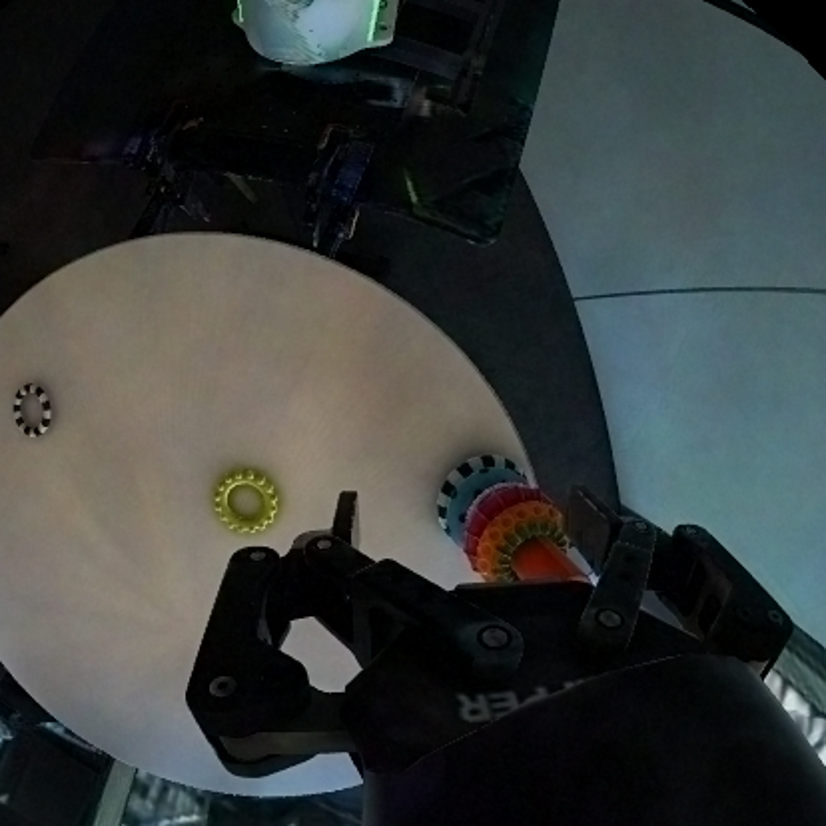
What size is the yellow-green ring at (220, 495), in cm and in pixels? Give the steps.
Real size ≈ 6.3 cm
Edge pixels: (223, 478), (267, 522)
Apparent size = √((267 − 223)² + (522 − 478)²) = 62 px
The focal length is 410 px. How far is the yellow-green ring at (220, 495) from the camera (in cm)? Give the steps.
Depth = focal length × real size / apparent size = 410 × 6.3 / 62 = 41.7 cm
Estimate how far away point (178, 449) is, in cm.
38.4
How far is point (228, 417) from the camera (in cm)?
38.1
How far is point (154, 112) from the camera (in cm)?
27.3
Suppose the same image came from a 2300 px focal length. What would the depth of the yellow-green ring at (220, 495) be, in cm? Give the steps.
Depth = focal length × real size / apparent size = 2300 × 6.3 / 62 = 233.7 cm
